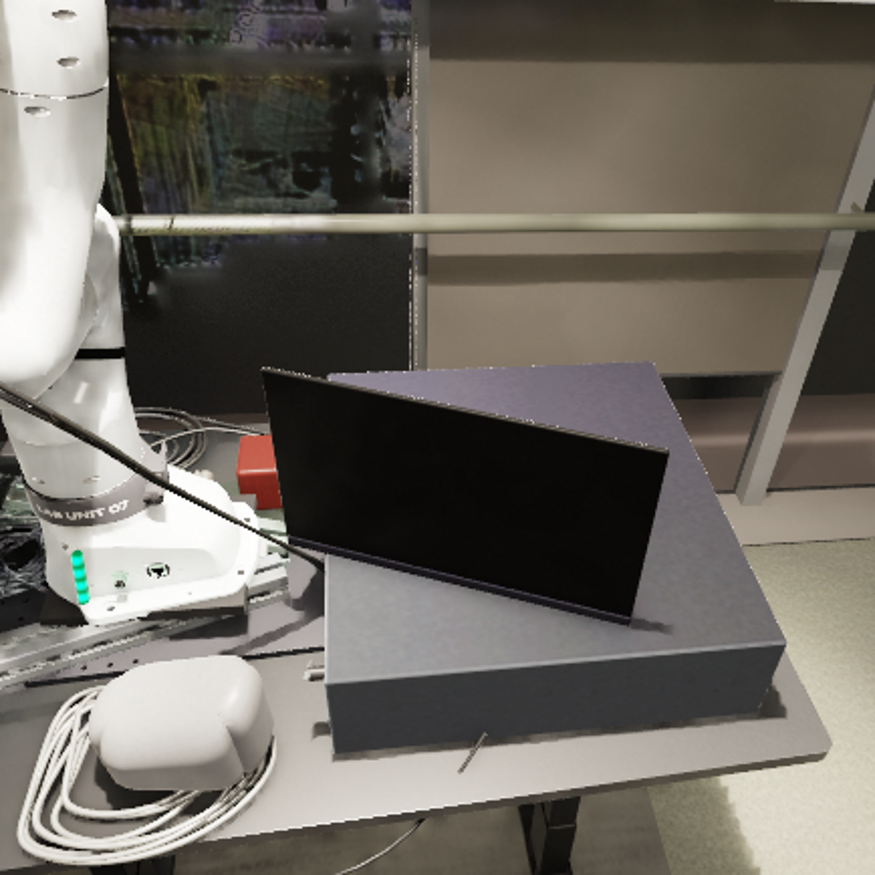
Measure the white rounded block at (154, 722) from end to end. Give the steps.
Real span ≈ 16.0 cm
Edge pixels: (88, 722), (273, 722)
Span in pixels = 273 − 88 = 185 px
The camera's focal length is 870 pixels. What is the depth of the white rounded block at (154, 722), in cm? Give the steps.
Depth = focal length × real span ÷ span in pixels = 870 × 16.0 ÷ 185 = 75.2 cm
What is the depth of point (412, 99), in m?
1.691
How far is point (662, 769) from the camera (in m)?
0.854
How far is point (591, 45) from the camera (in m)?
1.650
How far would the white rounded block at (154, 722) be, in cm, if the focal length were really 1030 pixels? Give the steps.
Depth = focal length × real span ÷ span in pixels = 1030 × 16.0 ÷ 185 = 89.1 cm
